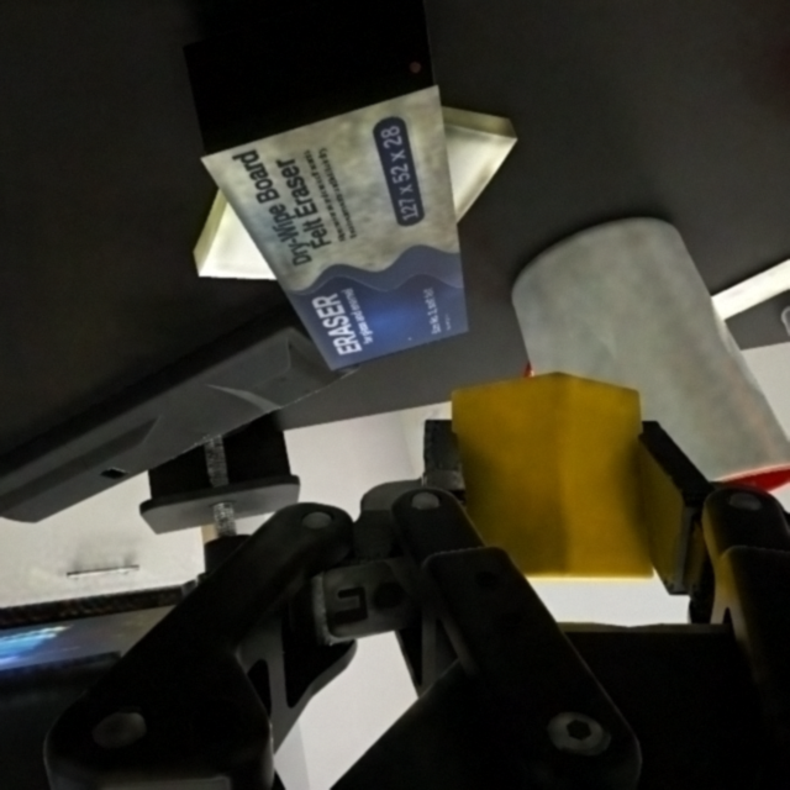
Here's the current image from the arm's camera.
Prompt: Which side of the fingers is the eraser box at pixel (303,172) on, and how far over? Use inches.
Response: 2.1 inches to the left

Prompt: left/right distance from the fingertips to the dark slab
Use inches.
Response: 5.6 inches to the left

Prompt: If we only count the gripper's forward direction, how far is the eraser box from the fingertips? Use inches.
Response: 0.6 inches

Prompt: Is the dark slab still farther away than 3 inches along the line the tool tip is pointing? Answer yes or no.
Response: yes

